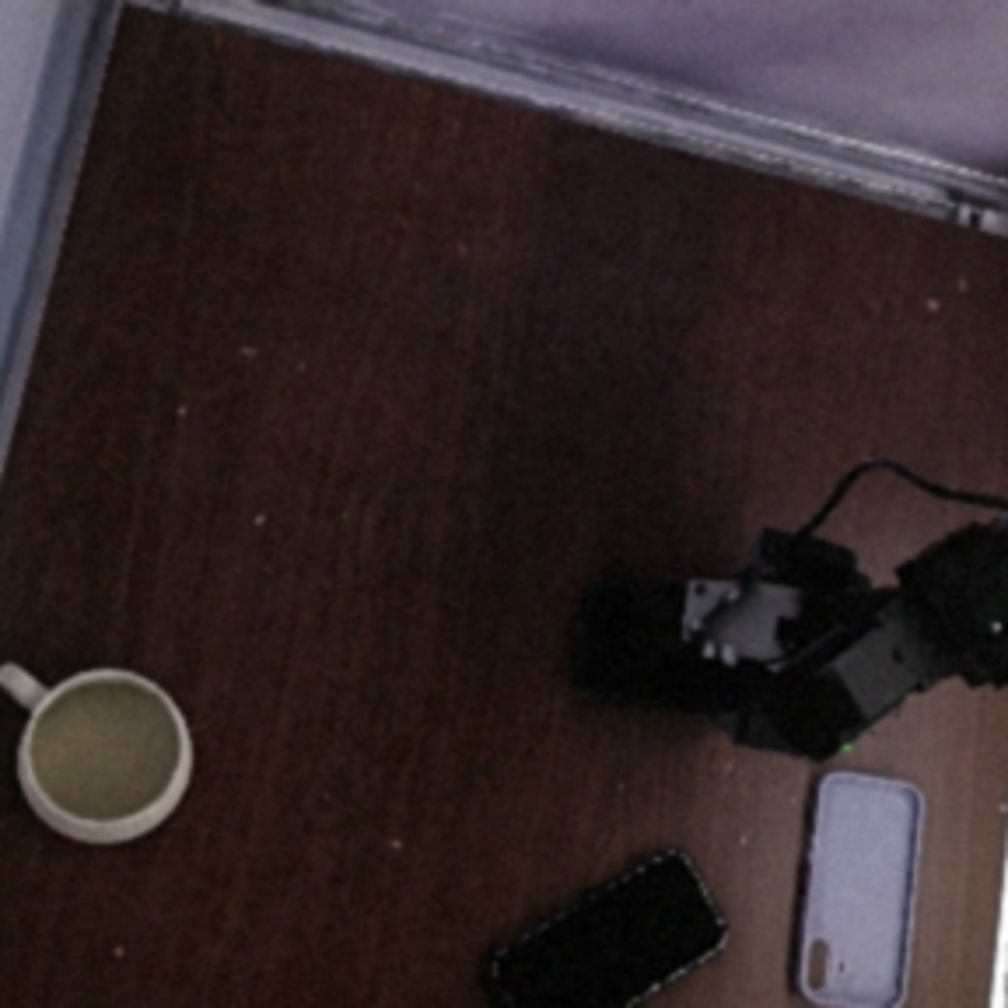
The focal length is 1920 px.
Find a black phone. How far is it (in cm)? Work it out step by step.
Location: (614, 957)
Opposite edges: (582, 903), (638, 997)
Size in pixels = √((638 − 582)² + (997 − 903)²) = 109 px
True size ≈ 6.9 cm
Distance = focal length × true size ÷ size in pixels = 1920 × 6.9 ÷ 109 = 121.5 cm
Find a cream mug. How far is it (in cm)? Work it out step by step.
Location: (78, 778)
Opposite edges: (18, 754), (192, 754)
Size in pixels = 192 − 18 = 174 px
True size ≈ 9.7 cm
Distance = focal length × true size ÷ size in pixels = 1920 × 9.7 ÷ 174 = 107.0 cm
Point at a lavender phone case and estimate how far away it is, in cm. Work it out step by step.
Location: (876, 932)
Opposite edges: (805, 885), (913, 896)
Size in pixels = √((913 − 805)² + (896 − 885)²) = 109 px
True size ≈ 7.6 cm
Distance = focal length × true size ÷ size in pixels = 1920 × 7.6 ÷ 109 = 133.9 cm
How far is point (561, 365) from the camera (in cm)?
131.5
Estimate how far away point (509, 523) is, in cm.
128.3
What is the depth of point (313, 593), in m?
1.24
